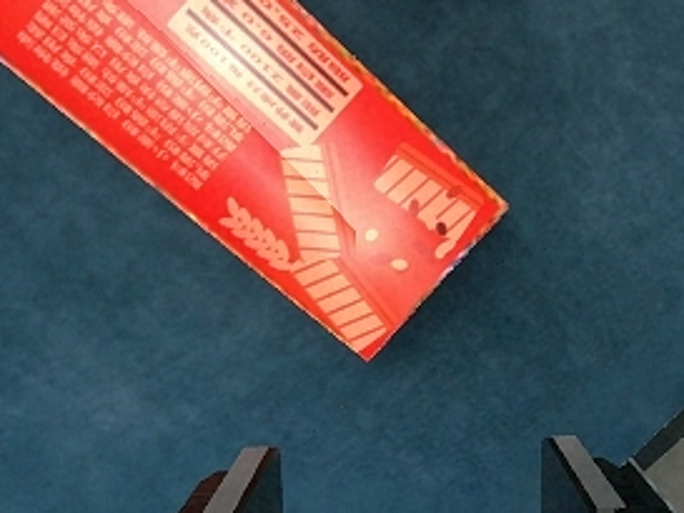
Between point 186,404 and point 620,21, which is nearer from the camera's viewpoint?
point 620,21

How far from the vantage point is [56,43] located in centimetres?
26.6

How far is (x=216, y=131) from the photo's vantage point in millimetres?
269

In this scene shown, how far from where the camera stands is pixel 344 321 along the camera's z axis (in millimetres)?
277

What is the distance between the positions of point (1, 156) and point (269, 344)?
13.8 centimetres

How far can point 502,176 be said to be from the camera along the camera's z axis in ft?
1.042

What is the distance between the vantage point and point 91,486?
0.347 metres

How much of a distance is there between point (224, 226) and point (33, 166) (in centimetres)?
10.4

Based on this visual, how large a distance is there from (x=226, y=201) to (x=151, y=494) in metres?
0.162

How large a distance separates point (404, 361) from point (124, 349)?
129mm

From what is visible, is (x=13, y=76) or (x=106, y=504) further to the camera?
(x=106, y=504)

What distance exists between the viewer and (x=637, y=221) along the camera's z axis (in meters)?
0.318

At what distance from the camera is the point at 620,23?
305 mm

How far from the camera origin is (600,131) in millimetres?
313

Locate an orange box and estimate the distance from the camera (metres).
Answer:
(362,171), 0.269 metres

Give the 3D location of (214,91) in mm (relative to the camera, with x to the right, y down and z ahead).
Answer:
(-45, -60, 267)

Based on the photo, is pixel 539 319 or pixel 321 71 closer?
pixel 321 71

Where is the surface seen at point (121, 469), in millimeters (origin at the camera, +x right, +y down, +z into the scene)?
(-103, 102, 345)
